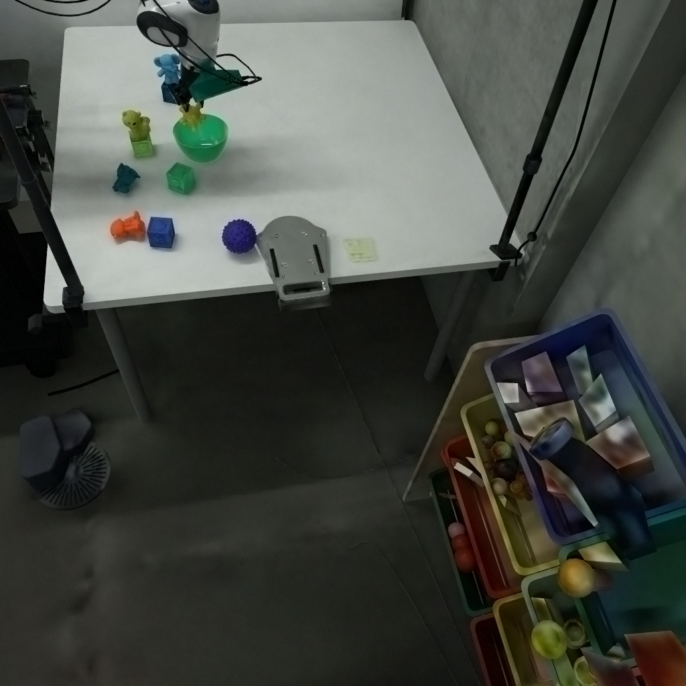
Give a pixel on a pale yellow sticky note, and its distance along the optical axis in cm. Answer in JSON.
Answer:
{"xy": [354, 246], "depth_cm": 161.4}

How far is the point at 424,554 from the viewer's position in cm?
190.8

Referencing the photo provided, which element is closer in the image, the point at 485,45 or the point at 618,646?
the point at 618,646

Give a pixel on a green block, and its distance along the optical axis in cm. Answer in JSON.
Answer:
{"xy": [178, 173], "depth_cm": 164.4}

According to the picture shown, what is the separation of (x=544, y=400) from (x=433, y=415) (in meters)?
0.937

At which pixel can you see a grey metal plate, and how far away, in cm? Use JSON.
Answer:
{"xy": [304, 279], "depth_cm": 151.3}

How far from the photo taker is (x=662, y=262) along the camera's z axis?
131.6 cm

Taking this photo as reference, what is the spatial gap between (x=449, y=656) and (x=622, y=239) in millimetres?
1225

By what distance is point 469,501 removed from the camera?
5.235 feet

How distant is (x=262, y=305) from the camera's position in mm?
2413

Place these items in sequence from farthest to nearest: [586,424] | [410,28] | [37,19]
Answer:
[410,28] → [37,19] → [586,424]

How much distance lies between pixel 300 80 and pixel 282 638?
171.7cm

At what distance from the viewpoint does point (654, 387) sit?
1.127m

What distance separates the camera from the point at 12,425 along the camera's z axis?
6.702 ft

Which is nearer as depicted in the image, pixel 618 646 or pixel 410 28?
pixel 618 646

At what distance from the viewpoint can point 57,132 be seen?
1775 mm

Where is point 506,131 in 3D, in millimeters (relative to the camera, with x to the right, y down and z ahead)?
(447, -579, 1692)

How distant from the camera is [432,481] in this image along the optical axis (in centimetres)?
180.3

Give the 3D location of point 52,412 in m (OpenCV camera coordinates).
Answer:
(-0.978, 0.234, 2.081)

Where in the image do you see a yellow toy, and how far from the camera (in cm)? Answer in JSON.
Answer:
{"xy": [132, 120], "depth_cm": 164.8}

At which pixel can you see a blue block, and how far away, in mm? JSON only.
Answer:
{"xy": [157, 237], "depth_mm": 1531}

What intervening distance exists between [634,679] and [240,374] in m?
1.564
